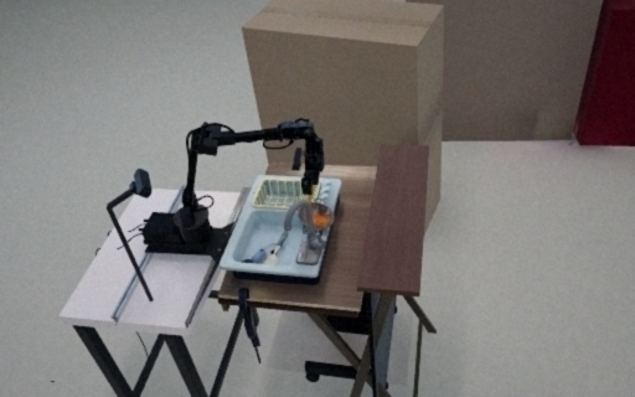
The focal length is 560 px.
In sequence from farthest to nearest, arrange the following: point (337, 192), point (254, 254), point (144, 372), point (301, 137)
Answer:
point (144, 372) > point (337, 192) > point (254, 254) > point (301, 137)

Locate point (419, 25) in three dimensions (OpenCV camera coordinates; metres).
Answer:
(0.379, -0.641, 2.086)

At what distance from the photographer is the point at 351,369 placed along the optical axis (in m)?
2.041

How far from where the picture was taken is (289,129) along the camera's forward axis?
145.3 cm

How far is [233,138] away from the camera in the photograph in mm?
1462

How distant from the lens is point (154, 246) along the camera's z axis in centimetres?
170.3

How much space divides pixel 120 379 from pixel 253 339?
1.899 feet

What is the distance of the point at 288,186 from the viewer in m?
1.745

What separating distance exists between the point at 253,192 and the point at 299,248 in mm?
287

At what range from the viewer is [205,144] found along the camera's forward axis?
4.698ft

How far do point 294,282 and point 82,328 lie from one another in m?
0.648

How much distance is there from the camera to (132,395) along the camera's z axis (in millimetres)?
1914

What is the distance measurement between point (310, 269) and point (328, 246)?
15.2cm

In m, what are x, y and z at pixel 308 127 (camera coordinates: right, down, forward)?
(-0.024, -0.183, 1.443)

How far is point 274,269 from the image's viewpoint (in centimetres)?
145.8

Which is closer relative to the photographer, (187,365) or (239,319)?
(187,365)

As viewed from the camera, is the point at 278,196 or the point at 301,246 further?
the point at 278,196
